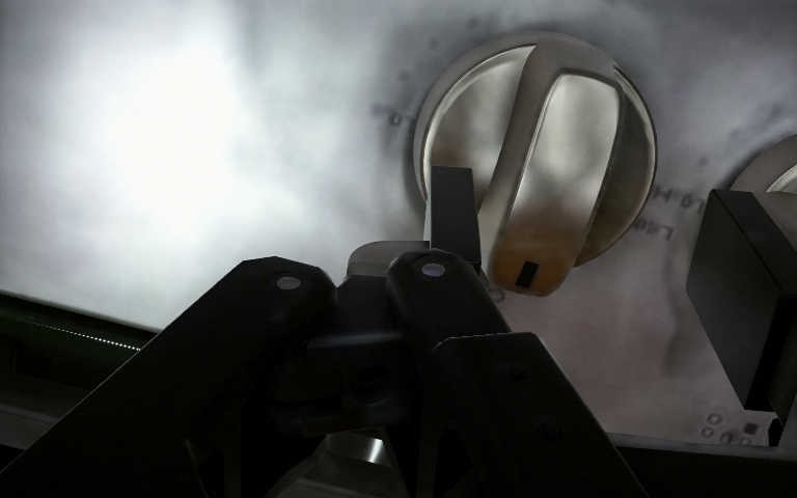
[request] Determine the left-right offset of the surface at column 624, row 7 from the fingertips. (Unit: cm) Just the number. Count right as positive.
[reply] +1.3
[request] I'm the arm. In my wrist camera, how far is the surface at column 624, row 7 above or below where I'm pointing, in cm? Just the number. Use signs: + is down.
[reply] -2.9
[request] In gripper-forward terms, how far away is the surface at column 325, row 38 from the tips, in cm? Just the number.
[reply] 4.3
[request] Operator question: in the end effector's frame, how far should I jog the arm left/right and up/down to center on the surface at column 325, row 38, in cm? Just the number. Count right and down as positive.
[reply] (-5.0, -2.2)
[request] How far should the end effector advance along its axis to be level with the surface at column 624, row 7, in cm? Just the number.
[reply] 4.7
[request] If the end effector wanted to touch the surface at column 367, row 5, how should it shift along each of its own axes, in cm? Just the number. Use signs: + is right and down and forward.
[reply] (-4.1, -2.9, +4.5)
